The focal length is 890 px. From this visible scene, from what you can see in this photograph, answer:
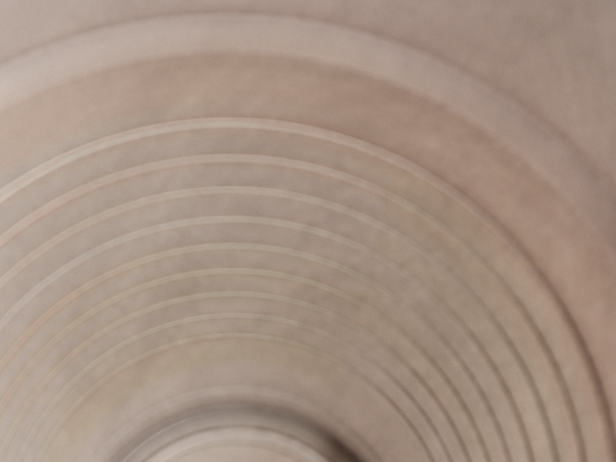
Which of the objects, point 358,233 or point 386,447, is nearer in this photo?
point 358,233

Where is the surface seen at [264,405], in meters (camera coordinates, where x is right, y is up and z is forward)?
(-0.008, -0.031, 0.162)

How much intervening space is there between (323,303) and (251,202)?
23 mm

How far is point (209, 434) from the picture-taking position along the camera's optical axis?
0.521 feet

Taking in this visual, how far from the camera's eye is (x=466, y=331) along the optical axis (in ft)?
0.370

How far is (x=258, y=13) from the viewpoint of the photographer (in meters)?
0.094

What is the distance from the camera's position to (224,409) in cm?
16.2

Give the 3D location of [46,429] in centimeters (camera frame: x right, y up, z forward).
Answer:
(-3.9, -2.9, 13.1)

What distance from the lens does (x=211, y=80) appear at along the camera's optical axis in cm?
9.9

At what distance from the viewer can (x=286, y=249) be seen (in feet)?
0.407

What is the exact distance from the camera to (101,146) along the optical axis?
0.102 m

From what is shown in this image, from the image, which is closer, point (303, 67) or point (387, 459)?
point (303, 67)

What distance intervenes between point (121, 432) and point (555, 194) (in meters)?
0.094

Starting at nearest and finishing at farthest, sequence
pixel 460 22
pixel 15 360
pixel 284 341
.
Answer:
1. pixel 460 22
2. pixel 15 360
3. pixel 284 341

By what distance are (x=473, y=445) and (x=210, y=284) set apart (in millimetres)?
43

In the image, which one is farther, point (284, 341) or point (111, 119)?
point (284, 341)

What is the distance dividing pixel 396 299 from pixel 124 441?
62mm

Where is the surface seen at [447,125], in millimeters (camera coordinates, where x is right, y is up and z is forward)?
(15, 11, 95)

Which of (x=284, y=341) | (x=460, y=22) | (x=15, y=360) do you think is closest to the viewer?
(x=460, y=22)

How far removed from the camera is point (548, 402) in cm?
10.0

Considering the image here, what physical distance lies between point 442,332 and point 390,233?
0.052ft

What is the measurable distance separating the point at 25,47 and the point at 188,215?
36 mm

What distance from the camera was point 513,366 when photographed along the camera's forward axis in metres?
0.106
